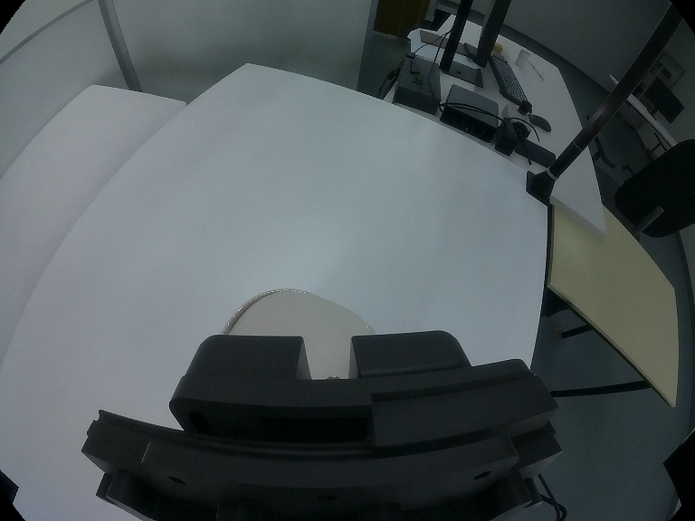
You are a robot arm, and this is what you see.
The stop button at pixel (519, 125) is how far from the camera, in centimeters? Leave out the unit. Answer: 60.4
Which of these is closer to the viewer: the monitor at pixel (447, 56) or the keyboard at pixel (499, 68)? Answer: monitor
Point (71, 373) — depth, in centimeters? Leave out the unit. Answer: 25.8
The phone at pixel (537, 152) and point (559, 425): which of them is farther from the lens? Answer: point (559, 425)
